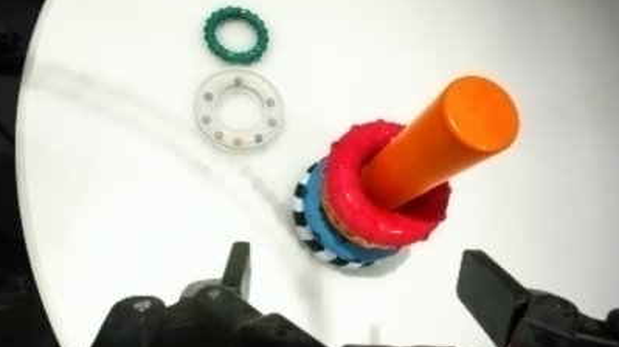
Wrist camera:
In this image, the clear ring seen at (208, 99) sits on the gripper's left.
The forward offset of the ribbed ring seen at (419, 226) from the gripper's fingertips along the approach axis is 0.087 m.
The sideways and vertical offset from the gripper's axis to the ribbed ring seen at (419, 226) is 0.062 m to the right and 0.023 m down.
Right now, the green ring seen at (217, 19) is 0.307 m from the gripper tips.
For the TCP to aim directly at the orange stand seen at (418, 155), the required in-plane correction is 0.042 m to the right and 0.033 m up.
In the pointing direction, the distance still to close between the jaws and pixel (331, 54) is 0.283 m.
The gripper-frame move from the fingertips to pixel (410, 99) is 0.107 m to the right, 0.048 m up and 0.272 m forward.
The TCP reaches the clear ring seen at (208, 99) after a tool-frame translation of 0.094 m to the left, 0.052 m up and 0.198 m forward.
